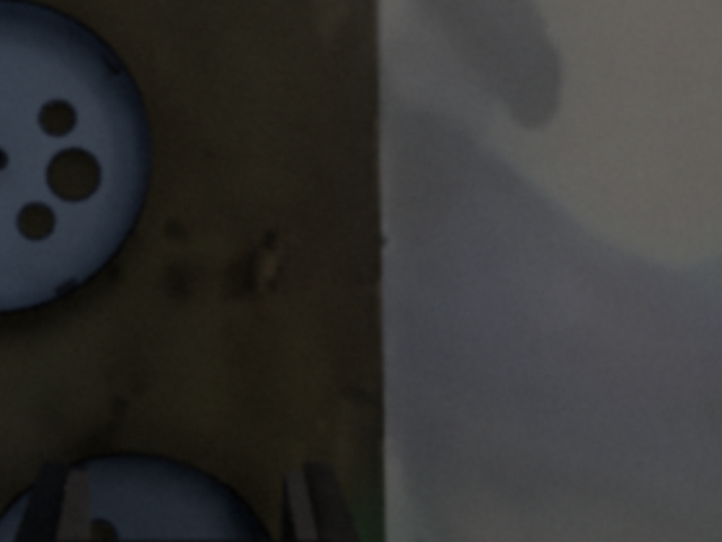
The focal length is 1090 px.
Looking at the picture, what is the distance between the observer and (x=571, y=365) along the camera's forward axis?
25.4 cm

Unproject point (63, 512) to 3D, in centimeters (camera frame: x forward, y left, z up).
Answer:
(15.1, 4.2, -3.4)

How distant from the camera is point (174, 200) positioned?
23.0 centimetres

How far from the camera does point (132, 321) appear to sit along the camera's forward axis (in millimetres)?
227

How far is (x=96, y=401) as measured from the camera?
0.225 m

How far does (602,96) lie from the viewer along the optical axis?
0.258m

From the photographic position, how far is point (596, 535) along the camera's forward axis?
0.253 metres

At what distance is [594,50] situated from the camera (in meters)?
0.258

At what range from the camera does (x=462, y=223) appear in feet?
0.820

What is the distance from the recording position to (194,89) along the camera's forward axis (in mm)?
232

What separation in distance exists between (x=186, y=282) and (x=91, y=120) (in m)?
0.040

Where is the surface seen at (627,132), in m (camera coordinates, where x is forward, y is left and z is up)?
(0.259, -0.059, 0.032)

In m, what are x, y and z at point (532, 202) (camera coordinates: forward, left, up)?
(0.254, -0.037, 0.016)

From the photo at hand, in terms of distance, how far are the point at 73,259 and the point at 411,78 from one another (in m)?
0.086
